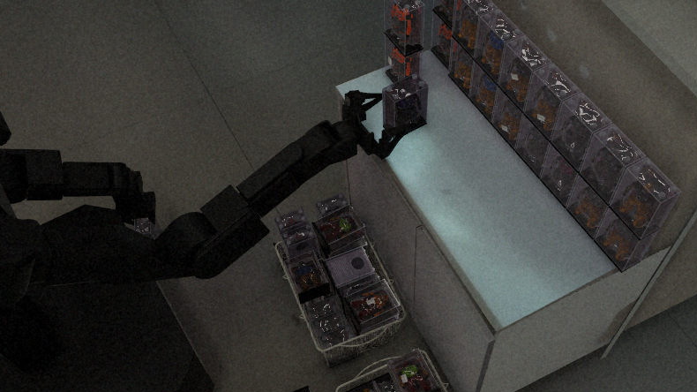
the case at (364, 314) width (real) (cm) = 12
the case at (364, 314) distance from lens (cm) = 170
